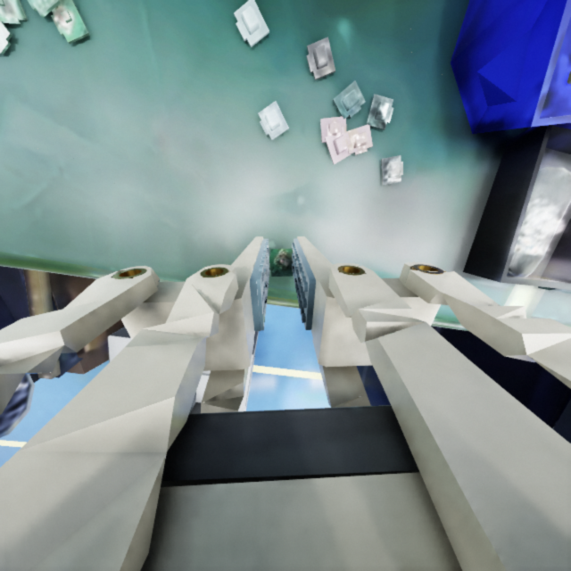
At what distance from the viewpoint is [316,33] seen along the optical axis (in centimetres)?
10.3

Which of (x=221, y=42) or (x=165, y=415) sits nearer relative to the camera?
(x=165, y=415)

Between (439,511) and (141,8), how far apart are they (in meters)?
0.21

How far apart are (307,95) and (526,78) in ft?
0.36

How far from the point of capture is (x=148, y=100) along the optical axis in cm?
10.8

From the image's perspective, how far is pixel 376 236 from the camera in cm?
13.4

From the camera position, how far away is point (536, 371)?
0.896 feet

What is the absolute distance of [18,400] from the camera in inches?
15.27

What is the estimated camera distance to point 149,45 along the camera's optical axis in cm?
10.1

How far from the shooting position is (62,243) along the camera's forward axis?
0.13m

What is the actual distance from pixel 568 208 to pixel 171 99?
0.28 m

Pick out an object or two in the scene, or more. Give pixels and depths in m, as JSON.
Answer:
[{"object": "small circuit board", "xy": [61, 13], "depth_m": 0.095}]

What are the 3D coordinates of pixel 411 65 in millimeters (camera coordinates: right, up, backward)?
(78, 136, -109)

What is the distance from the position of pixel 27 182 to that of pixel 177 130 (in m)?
0.11

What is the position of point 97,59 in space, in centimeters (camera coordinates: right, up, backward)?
(-10.9, 13.1, -10.2)

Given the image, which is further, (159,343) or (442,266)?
(442,266)

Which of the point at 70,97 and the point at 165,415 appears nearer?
the point at 165,415

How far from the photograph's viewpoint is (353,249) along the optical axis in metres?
0.14
